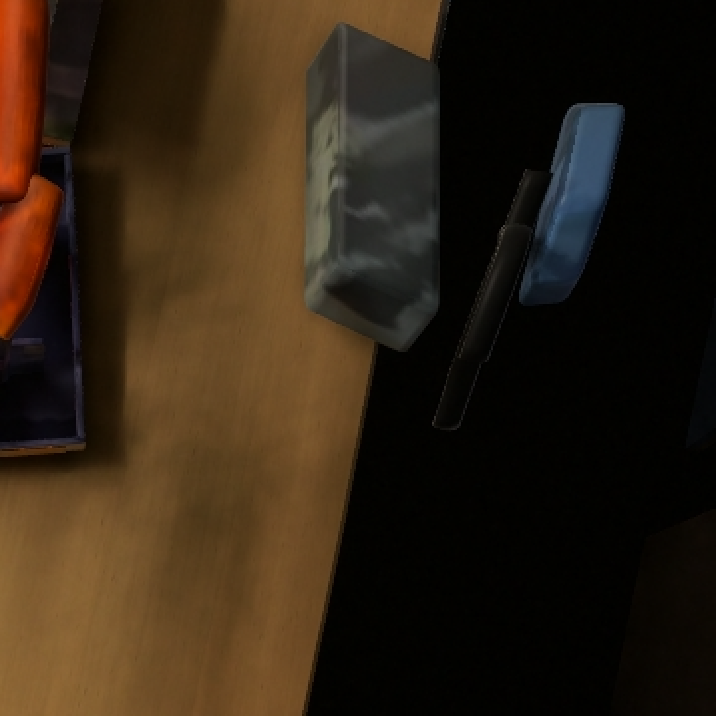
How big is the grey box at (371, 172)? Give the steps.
Actual size ~ 13.1 cm
Edge pixels: (371, 34), (371, 337)
Size in the image = 337 - 34 = 303 px
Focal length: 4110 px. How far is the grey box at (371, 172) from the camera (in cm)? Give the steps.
Distance from the camera = focal length * actual size / size in the image = 4110 * 13.1 / 303 = 177.7 cm
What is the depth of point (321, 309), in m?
1.78
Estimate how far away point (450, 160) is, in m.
2.75
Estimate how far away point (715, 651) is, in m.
2.34
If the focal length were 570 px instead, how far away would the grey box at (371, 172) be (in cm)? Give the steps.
Distance from the camera = focal length * actual size / size in the image = 570 * 13.1 / 303 = 24.6 cm
